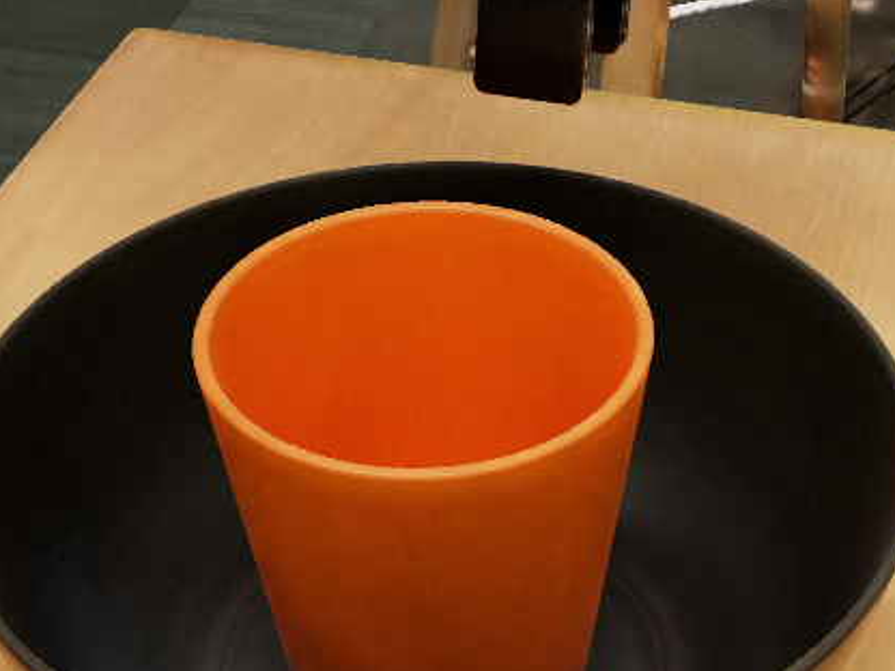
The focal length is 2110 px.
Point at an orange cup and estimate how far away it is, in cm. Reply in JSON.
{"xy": [433, 482], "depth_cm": 32.9}
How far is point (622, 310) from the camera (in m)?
0.367
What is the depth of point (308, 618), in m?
0.366
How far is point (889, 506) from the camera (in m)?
0.371
